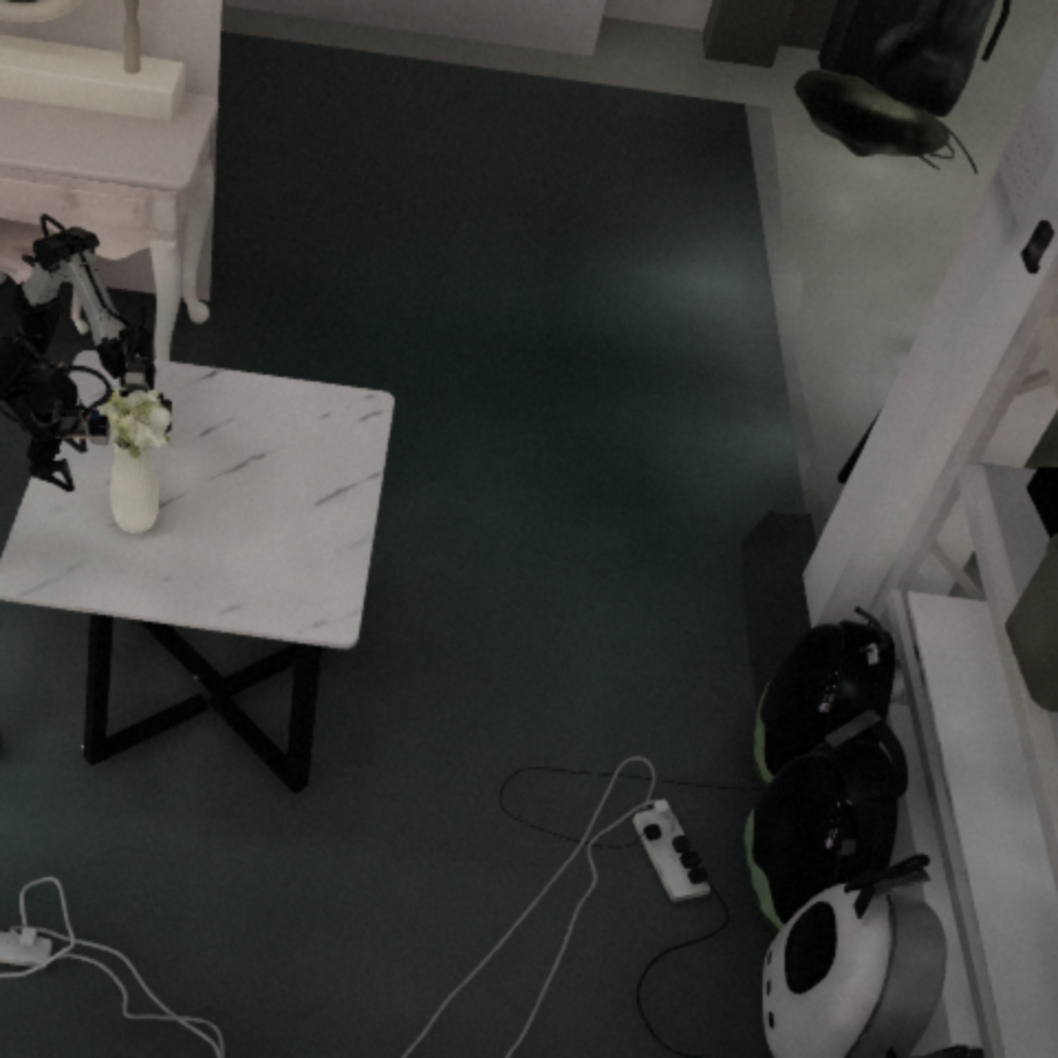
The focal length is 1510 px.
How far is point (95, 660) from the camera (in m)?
3.24
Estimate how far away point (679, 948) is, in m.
3.33
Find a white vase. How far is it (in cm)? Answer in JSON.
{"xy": [131, 514], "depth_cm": 294.7}
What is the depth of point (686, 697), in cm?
380.8
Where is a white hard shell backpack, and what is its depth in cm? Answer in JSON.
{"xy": [838, 964], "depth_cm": 296.4}
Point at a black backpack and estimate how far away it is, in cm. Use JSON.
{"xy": [836, 807], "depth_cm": 313.8}
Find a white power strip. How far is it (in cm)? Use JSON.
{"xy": [653, 823], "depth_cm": 351.1}
